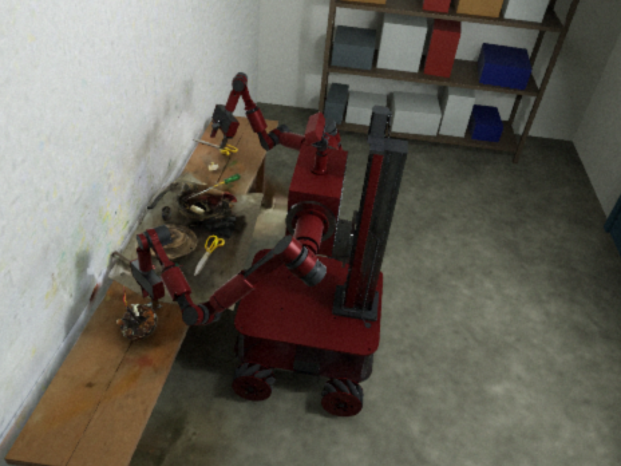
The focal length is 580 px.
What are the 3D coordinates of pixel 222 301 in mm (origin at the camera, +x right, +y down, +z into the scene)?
(-287, 226, 1886)

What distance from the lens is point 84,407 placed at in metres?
1.82

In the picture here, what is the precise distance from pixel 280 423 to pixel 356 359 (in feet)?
1.39

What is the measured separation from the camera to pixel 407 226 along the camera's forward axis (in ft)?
11.46

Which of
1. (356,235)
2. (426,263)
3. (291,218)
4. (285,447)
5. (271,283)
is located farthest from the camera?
(426,263)

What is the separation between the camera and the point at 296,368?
2432mm

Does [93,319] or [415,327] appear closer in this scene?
[93,319]

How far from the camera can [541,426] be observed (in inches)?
99.10

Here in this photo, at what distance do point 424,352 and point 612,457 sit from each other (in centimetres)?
86.7

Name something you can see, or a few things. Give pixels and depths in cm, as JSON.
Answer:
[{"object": "copper wound stator", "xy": [138, 315], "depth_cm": 205.0}]

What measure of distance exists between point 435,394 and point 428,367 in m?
0.15

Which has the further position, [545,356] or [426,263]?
[426,263]

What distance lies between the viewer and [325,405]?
2405 millimetres

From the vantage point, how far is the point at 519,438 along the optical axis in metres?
2.46

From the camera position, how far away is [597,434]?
2513 mm

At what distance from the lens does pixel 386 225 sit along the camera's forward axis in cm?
218.4

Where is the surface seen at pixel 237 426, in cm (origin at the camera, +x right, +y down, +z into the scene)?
(-30.3, 80.3, 238.1)

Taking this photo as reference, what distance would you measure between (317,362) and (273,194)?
4.826 ft
